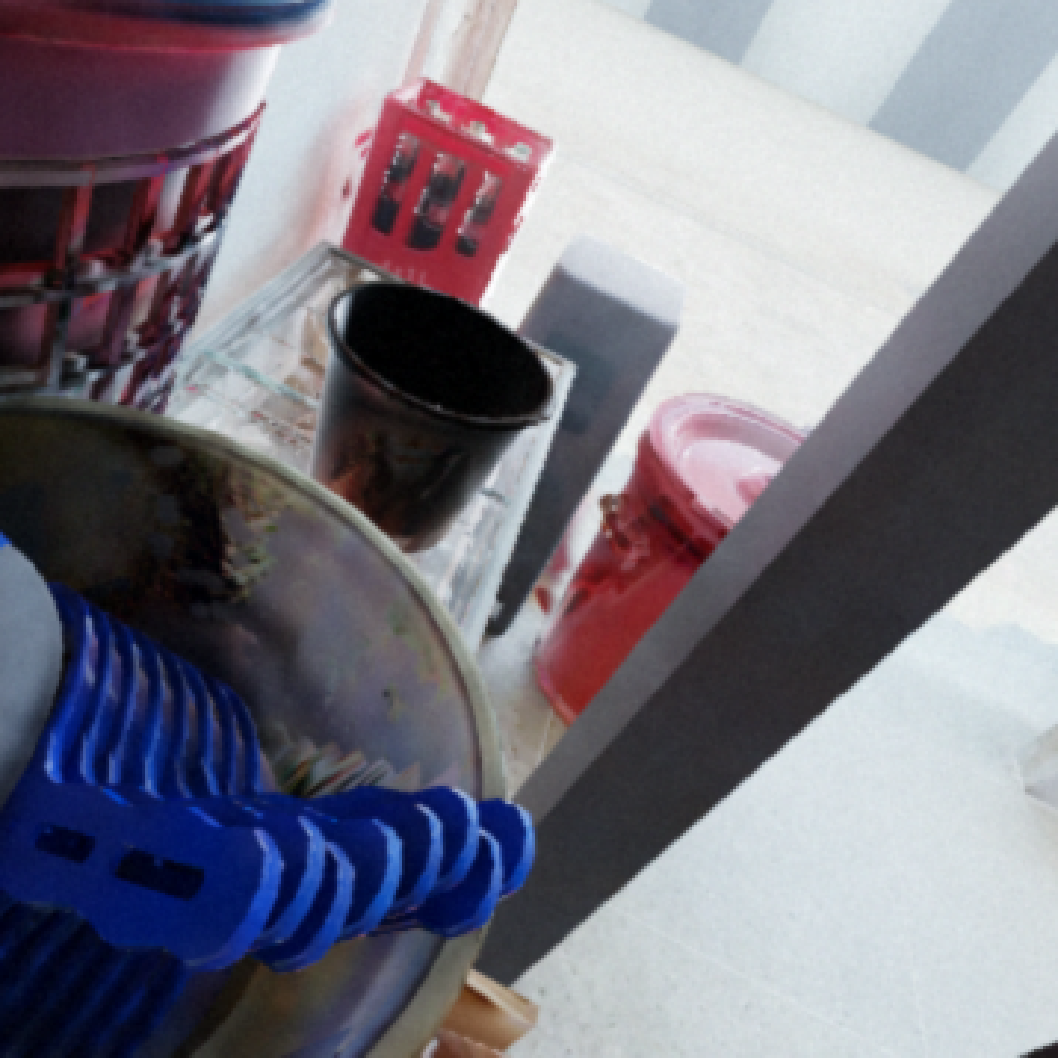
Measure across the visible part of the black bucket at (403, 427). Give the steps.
True size: about 21.8 cm
Edges: (325, 333), (494, 469)
Apparent size = sqrt((494 - 325)^2 + (469 - 333)^2) = 217 px
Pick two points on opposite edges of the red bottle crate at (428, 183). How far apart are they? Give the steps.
True size: about 29.2 cm
Edges: (366, 156), (522, 225)
Apparent size = sqrt((522 - 366)^2 + (225 - 156)^2) = 171 px
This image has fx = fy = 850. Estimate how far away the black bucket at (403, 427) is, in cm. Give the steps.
Depth = focal length * true size / apparent size = 850 * 21.8 / 217 = 85.4 cm
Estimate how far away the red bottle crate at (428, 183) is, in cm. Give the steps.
Depth = focal length * true size / apparent size = 850 * 29.2 / 171 = 145.1 cm
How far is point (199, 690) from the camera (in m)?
0.300
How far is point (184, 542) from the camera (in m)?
0.343
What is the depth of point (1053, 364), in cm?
60.0
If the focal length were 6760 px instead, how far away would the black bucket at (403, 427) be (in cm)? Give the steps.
Depth = focal length * true size / apparent size = 6760 * 21.8 / 217 = 679.1 cm
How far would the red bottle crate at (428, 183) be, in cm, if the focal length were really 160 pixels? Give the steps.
Depth = focal length * true size / apparent size = 160 * 29.2 / 171 = 27.3 cm
